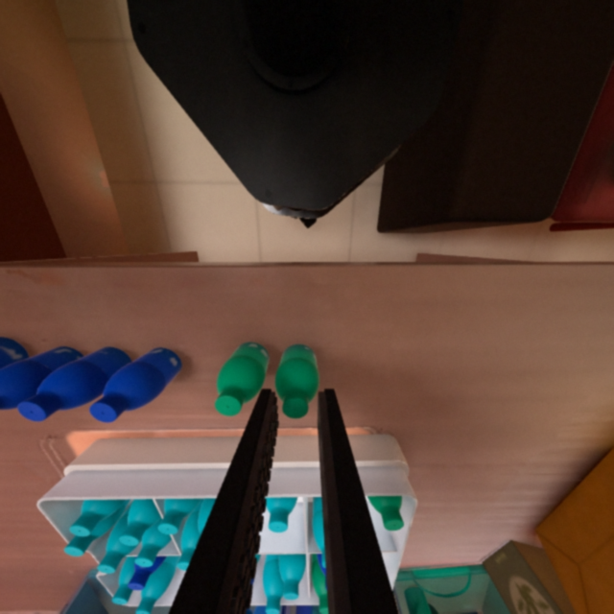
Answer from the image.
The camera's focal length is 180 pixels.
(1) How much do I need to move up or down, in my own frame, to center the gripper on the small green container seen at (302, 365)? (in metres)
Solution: 0.011 up
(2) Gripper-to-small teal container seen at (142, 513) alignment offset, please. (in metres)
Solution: 0.110 left and 0.104 down
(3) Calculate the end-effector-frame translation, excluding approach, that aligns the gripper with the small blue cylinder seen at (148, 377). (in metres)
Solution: 0.084 left and 0.004 up
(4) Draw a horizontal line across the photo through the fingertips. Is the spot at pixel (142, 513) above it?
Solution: no
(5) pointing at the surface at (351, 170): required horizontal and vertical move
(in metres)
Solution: 0.094 right and 0.217 up
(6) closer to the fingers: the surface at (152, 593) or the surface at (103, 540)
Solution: surface at (103, 540)
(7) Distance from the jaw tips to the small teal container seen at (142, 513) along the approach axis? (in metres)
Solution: 0.009
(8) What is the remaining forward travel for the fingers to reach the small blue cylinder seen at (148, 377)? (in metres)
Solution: 0.019
